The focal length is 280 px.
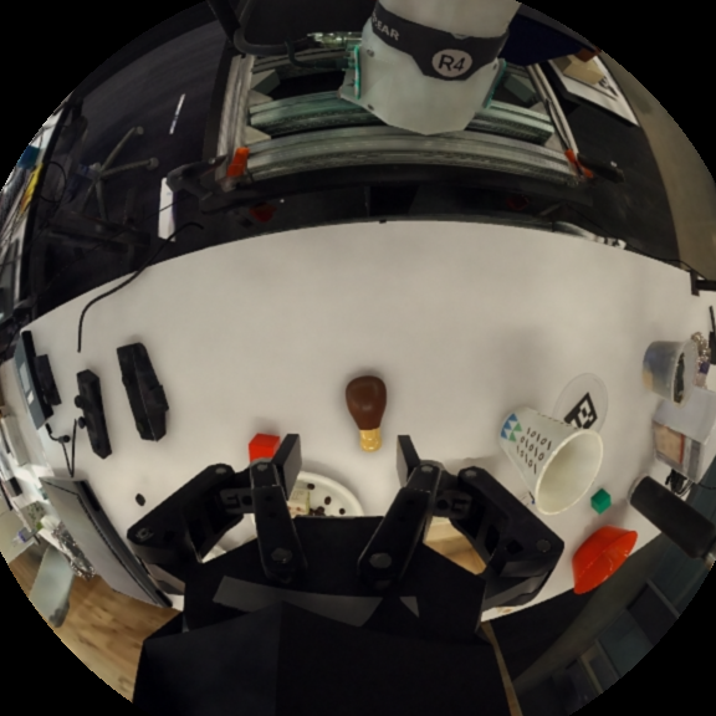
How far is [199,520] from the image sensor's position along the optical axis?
81 mm

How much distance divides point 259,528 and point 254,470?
4.2cm

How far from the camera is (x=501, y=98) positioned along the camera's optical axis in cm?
26.3

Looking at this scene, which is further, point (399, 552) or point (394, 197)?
point (394, 197)

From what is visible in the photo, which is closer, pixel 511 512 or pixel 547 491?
pixel 511 512

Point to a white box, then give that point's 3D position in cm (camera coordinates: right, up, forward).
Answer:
(669, 419), at (55.1, -9.8, 25.5)

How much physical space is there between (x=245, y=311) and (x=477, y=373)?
0.26m

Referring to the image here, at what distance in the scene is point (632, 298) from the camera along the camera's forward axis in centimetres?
26.7

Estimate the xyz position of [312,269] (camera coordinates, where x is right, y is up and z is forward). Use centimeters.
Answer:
(-4.7, 9.2, 27.4)

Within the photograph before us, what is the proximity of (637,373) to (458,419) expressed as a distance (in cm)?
33.9

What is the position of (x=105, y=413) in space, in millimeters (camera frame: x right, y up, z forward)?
(-405, -82, 306)

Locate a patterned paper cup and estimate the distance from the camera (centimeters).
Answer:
[552,476], 23.5 centimeters

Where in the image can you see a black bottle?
(645,495)

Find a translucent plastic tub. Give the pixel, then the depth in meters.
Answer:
(665, 377), 0.224 meters

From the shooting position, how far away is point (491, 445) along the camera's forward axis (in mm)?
301

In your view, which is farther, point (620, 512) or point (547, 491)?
point (620, 512)

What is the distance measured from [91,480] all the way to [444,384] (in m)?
0.67

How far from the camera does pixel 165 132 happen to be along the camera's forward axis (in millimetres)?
897

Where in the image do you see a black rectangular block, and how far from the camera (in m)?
(86,385), 0.271 m

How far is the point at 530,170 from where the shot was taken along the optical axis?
0.27m

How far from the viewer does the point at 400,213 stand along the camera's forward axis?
0.57 m

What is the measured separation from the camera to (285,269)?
27.5 cm

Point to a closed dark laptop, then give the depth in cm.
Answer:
(123,578), 34.6 cm
